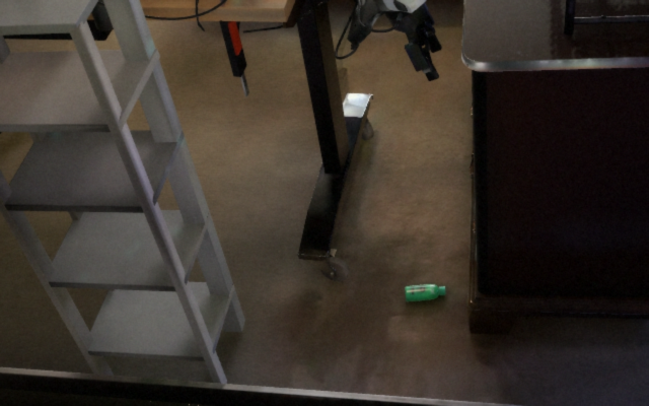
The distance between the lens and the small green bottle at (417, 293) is two hundred twelve centimetres.
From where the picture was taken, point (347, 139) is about two hundred thirty-two centimetres away.
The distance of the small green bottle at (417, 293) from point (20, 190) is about ninety-six centimetres.
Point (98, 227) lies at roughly one hundred ninety centimetres from the camera.
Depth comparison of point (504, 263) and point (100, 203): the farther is point (504, 263).
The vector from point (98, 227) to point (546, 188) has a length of ninety-five centimetres.
